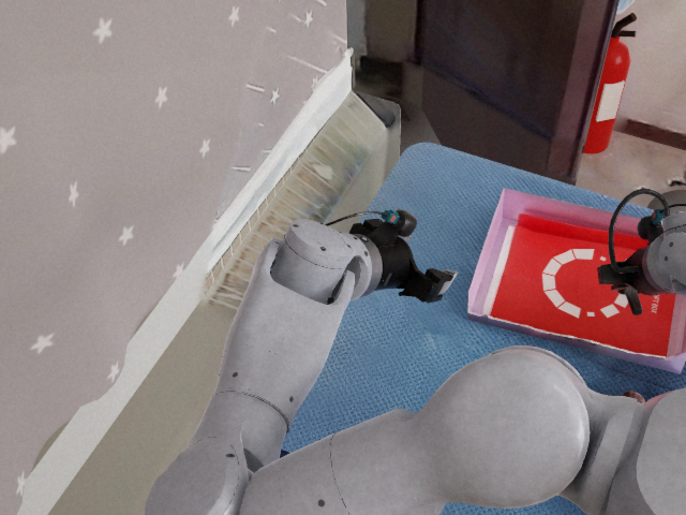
Input: Can you tell how far the open cardboard box seen at [482, 281] is from the camera?
a) 57 inches
b) 115 inches
c) 81 inches
Output: a) 57 inches
Input: How far off is the spot at pixel [284, 427] from whoever took this picture?
a) 35 inches
b) 23 inches
Output: a) 35 inches
Input: Find the distance between the spot at pixel [234, 392] and the open cardboard box seen at [482, 281].
a) 50 inches
b) 14 inches
c) 26 inches
Output: c) 26 inches
Input: Tell me if the spot at pixel [234, 392] is farther away than the spot at pixel [524, 229].
a) Yes
b) No
Output: b) No
Input: what is distance of the spot at pixel [555, 281] to the camera
a) 57 inches
b) 39 inches
Output: a) 57 inches
Input: Tell me the distance between the camera and the spot at pixel [464, 395].
a) 41 inches
b) 18 inches
c) 27 inches
Output: c) 27 inches
Input: How far does the camera sit from the spot at pixel [324, 280]?
a) 39 inches
b) 56 inches
Output: a) 39 inches
Input: Give the depth of the spot at pixel [207, 475] relative to the camera.
a) 19 inches
b) 31 inches
c) 12 inches
Output: b) 31 inches
